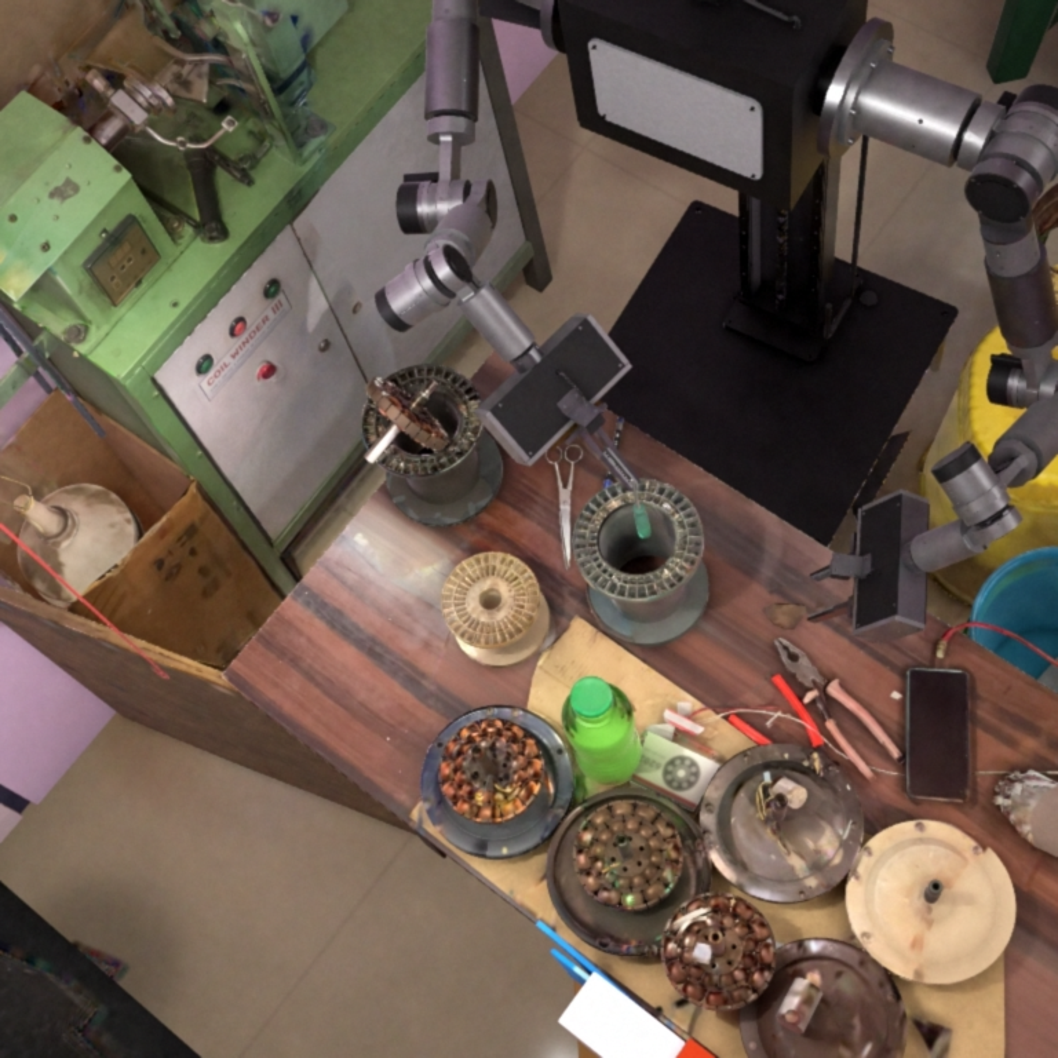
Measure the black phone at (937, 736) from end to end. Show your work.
True size ~ 16.4 cm
Opposite edges: (937, 669), (937, 801)
Size in the image = 801 - 669 = 132 px
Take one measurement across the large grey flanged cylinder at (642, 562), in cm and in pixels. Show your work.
True size ~ 14.6 cm
Opposite edges: (581, 573), (702, 553)
Size in the image = sqrt((702 - 581)**2 + (573 - 553)**2) = 123 px
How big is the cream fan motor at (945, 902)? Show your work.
True size ~ 18.9 cm
Opposite edges: (845, 902), (1015, 902)
Size in the image = 1015 - 845 = 170 px
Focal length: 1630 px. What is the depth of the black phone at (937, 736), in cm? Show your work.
Distance from the camera = focal length * true size / size in the image = 1630 * 16.4 / 132 = 202.5 cm
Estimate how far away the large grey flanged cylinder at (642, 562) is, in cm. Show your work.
Distance from the camera = focal length * true size / size in the image = 1630 * 14.6 / 123 = 193.5 cm
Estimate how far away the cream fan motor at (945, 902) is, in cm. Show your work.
Distance from the camera = focal length * true size / size in the image = 1630 * 18.9 / 170 = 181.2 cm
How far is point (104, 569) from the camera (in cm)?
259.4
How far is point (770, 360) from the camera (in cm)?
270.3
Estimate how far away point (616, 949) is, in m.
1.883
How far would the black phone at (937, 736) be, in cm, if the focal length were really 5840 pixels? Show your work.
Distance from the camera = focal length * true size / size in the image = 5840 * 16.4 / 132 = 725.6 cm
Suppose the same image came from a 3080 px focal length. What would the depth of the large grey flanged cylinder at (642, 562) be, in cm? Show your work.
Distance from the camera = focal length * true size / size in the image = 3080 * 14.6 / 123 = 365.6 cm
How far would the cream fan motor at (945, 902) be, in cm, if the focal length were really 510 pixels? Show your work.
Distance from the camera = focal length * true size / size in the image = 510 * 18.9 / 170 = 56.7 cm
